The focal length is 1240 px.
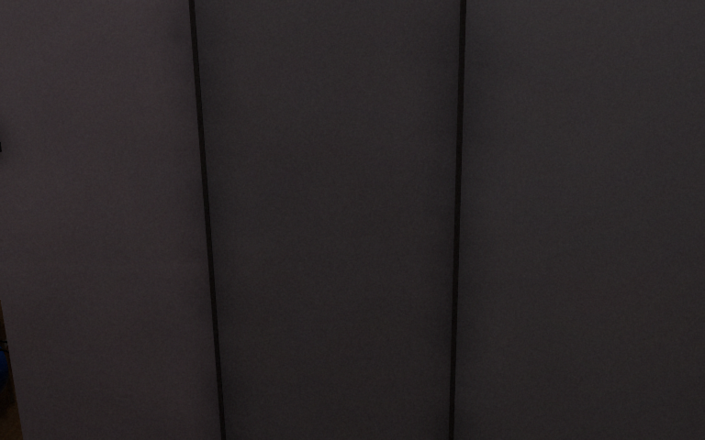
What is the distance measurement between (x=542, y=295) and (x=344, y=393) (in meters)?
0.395

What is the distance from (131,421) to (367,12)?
90.3 cm

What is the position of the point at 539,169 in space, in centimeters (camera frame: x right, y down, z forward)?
(26.9, -7.3, 179.3)

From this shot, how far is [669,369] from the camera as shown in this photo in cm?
187.9

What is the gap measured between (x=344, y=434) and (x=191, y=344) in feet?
0.991

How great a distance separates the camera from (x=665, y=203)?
176.2 centimetres

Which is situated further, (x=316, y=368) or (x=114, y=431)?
(x=114, y=431)

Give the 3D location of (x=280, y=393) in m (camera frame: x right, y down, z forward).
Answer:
(-0.122, 0.294, 2.104)

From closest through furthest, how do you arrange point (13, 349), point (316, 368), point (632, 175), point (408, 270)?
point (632, 175)
point (408, 270)
point (316, 368)
point (13, 349)

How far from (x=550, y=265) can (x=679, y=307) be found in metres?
0.198

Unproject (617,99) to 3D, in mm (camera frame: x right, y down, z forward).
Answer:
(365, -166, 1715)

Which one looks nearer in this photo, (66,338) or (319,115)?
(319,115)

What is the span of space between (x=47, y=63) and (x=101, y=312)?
448 millimetres

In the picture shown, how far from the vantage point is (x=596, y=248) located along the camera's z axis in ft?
5.983

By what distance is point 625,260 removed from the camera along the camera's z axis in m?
1.819

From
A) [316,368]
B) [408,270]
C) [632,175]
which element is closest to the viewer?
[632,175]

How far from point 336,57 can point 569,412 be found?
672 millimetres

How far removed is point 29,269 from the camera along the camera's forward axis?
2134 millimetres

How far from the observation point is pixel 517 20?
1.704 meters

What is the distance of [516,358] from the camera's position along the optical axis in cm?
194.5

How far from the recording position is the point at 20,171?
6.719ft

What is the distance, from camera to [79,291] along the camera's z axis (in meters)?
2.126

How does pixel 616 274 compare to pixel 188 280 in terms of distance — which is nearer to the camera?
pixel 616 274
